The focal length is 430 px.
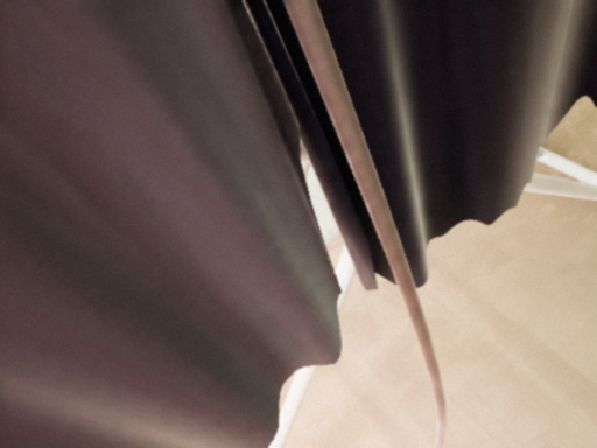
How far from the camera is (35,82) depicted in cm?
7.7

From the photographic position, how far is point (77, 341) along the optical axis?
0.103 metres

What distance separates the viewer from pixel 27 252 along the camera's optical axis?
87mm

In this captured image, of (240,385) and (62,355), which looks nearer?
(62,355)

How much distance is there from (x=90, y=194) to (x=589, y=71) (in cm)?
30.4

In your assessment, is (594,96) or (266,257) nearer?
(266,257)

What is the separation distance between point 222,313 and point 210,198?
0.177ft

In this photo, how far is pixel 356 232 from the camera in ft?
0.649

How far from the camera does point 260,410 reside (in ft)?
0.593

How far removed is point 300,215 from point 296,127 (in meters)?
0.039

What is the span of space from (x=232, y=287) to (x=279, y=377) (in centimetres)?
8.1

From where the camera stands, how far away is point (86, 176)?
3.67 inches

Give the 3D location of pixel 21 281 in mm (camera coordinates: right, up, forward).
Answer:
(-57, -12, 88)

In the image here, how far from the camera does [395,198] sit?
0.190 meters

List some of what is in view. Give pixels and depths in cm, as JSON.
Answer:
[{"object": "iron cord", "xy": [359, 153], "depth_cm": 12.0}]

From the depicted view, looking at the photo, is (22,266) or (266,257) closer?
(22,266)

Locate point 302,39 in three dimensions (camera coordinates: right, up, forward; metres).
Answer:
(0.001, 0.042, 0.097)

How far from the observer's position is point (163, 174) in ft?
0.331
